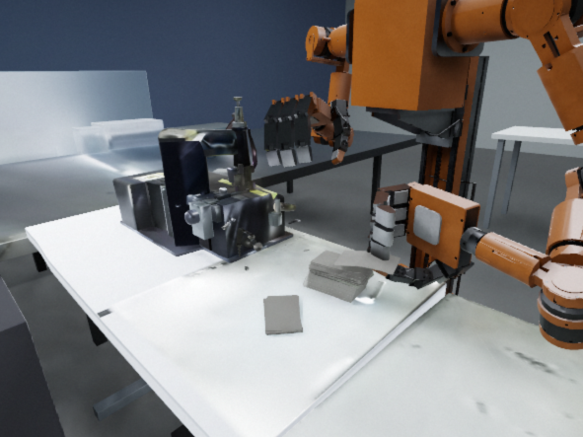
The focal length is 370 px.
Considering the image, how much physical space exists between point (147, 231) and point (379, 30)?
0.851 m

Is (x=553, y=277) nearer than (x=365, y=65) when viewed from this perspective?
Yes

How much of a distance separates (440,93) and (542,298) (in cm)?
61.3

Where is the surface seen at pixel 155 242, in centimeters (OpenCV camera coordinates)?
(-36.2, 6.3, 97.3)

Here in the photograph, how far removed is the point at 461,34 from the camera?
2.738ft

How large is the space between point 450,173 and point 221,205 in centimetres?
75.8

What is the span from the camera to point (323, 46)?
4.298 feet

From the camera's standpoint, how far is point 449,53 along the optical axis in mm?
877

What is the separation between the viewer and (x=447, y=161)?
1.228 m

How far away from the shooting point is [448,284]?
139.2 cm

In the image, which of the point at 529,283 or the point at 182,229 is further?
the point at 182,229

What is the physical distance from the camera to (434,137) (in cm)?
117.5

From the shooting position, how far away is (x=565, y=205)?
627mm

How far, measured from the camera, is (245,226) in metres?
0.887

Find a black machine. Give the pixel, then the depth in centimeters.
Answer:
(187, 192), 89.7 centimeters

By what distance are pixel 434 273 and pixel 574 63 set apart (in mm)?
418

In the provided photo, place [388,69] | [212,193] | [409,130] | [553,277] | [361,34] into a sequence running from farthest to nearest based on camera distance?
[409,130], [361,34], [388,69], [212,193], [553,277]

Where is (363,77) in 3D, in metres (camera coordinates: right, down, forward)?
(0.214, -0.420, 1.107)
